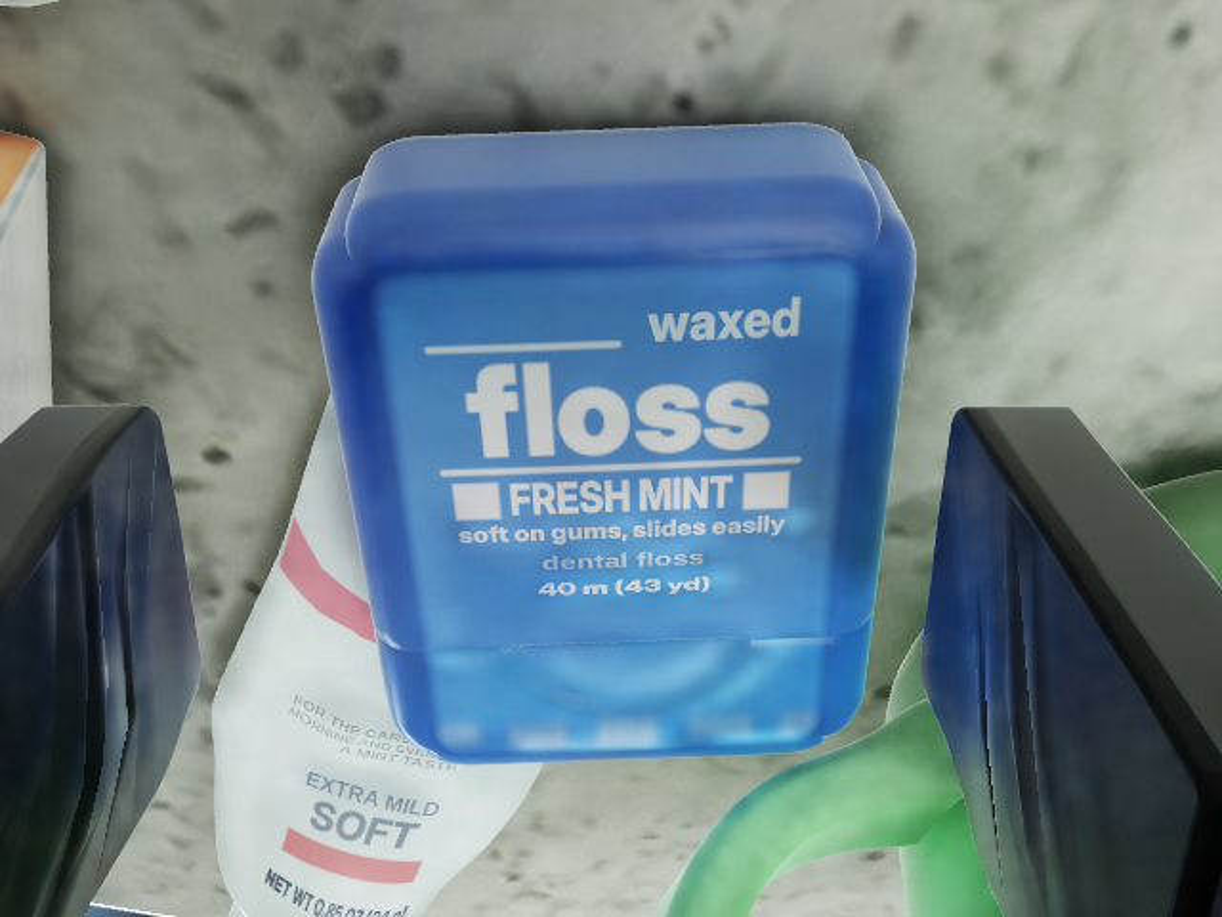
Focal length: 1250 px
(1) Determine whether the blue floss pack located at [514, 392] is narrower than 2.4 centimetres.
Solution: No
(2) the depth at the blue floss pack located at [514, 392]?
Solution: About 8.4 centimetres
